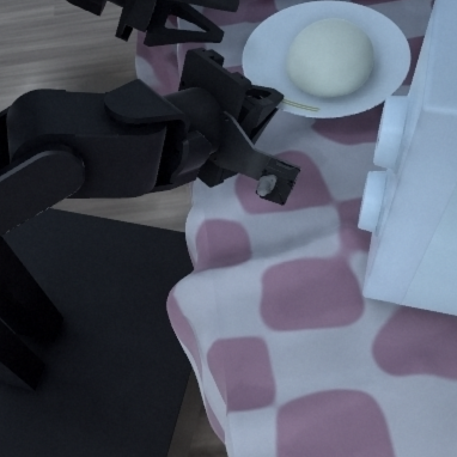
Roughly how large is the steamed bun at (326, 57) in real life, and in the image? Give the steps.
Physical span ≈ 8.0 cm
Endpoints: (287, 57), (374, 57)
Apparent span = 374 − 287 = 87 px
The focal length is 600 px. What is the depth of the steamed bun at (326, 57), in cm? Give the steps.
Depth = focal length × physical span ÷ apparent span = 600 × 8.0 ÷ 87 = 55.2 cm
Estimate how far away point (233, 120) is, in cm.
47.2
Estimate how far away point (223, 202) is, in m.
0.60
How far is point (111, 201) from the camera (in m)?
1.56
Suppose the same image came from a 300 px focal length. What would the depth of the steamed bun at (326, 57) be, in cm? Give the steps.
Depth = focal length × physical span ÷ apparent span = 300 × 8.0 ÷ 87 = 27.6 cm
